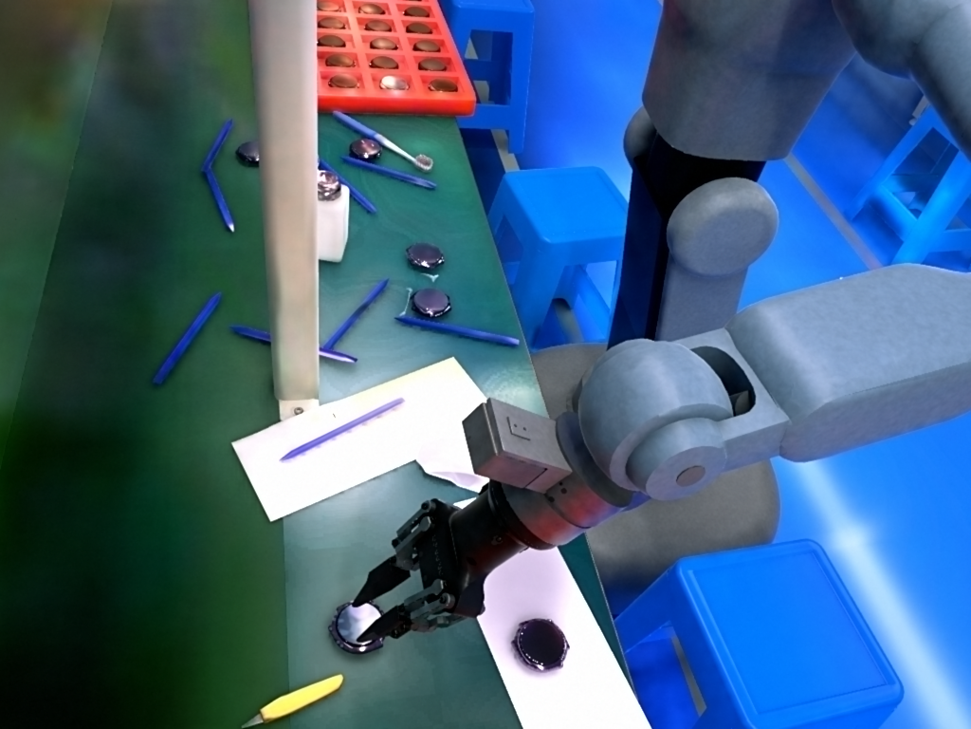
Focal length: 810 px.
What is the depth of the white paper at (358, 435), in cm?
88.3
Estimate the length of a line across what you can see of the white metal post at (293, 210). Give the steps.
True size ~ 4.6 cm
Edge pixels: (262, 210), (317, 210)
Size in the image = 317 - 262 = 55 px
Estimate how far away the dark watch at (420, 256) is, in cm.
105.8
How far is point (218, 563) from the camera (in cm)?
72.6
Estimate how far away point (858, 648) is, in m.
1.118
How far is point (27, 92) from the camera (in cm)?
117.0
